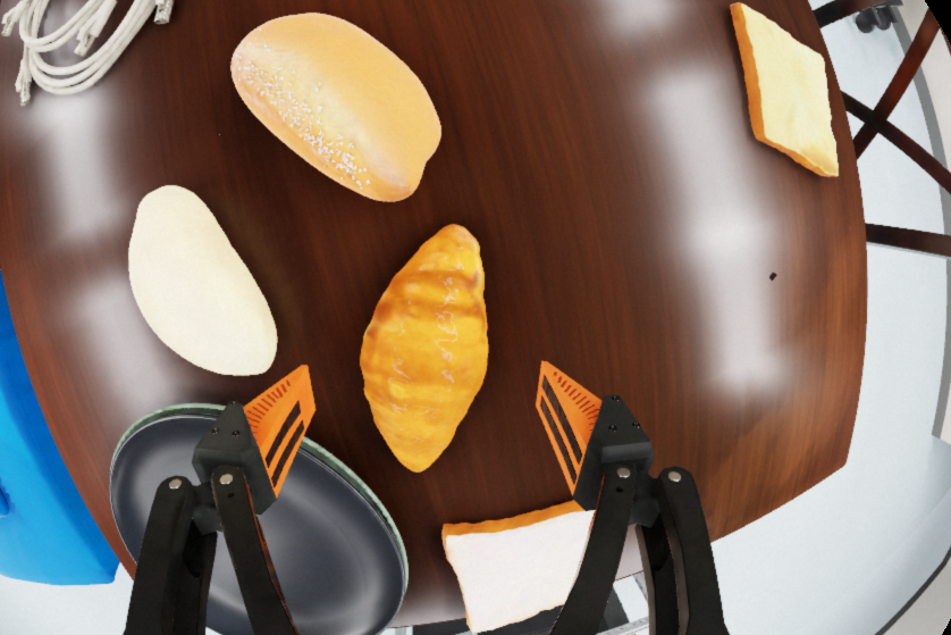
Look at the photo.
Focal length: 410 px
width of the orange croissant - 6.7 centimetres
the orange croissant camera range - 20.0 centimetres
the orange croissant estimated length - 11.1 centimetres
